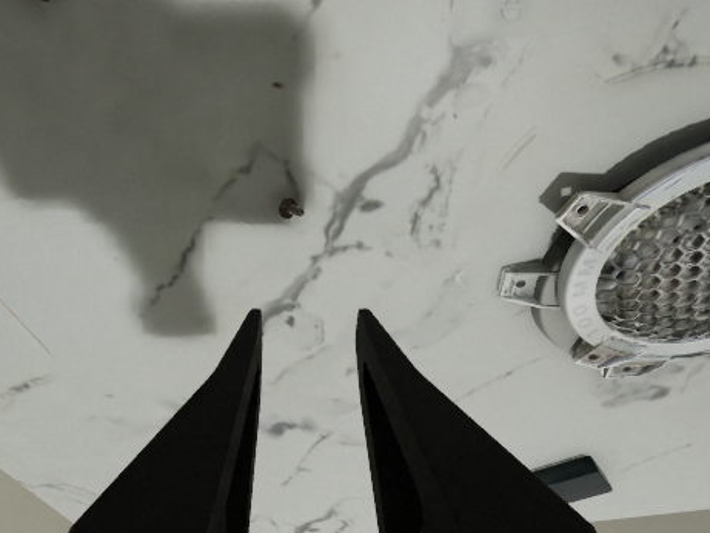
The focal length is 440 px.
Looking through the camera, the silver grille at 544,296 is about 8.1 inches away.
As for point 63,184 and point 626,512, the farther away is point 626,512.
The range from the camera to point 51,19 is 4.4 inches.
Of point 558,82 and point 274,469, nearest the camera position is point 558,82.
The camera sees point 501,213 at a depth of 7.1 inches.
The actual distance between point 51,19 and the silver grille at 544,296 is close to 8.3 inches.
